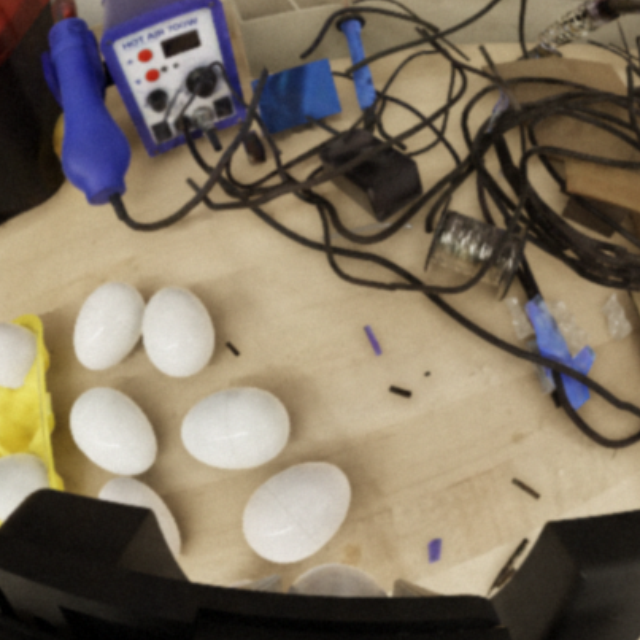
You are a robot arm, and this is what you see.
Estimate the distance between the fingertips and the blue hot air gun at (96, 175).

29.9 centimetres

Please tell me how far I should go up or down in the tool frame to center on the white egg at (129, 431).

up 1.4 centimetres

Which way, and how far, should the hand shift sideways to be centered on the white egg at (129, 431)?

left 11.7 centimetres

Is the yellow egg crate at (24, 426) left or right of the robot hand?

left

